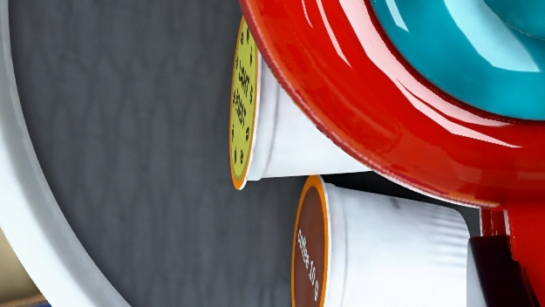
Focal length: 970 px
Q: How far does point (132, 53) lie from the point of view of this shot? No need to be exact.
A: 29 centimetres.
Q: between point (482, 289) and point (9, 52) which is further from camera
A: Point (9, 52).
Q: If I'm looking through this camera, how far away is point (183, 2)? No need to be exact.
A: 28 centimetres.
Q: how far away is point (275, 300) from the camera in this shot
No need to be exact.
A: 31 centimetres.
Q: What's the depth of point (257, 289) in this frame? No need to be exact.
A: 31 centimetres.
